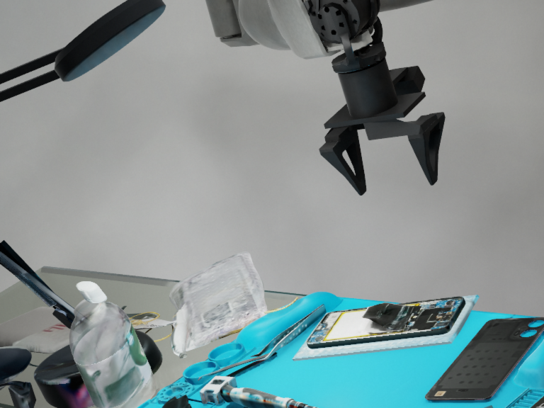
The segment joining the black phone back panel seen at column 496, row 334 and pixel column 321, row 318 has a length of 0.26 meters.
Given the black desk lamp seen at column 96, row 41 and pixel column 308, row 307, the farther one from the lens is pixel column 308, row 307.
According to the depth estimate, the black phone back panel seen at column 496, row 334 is 1.85 meters from the camera.
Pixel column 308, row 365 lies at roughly 1.93 meters from the camera.
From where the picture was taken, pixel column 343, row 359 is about 1.91 meters away.
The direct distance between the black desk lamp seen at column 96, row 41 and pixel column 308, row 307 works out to 0.47 meters.
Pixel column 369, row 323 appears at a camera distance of 1.95 meters.
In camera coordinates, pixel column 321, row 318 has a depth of 2.04 meters.
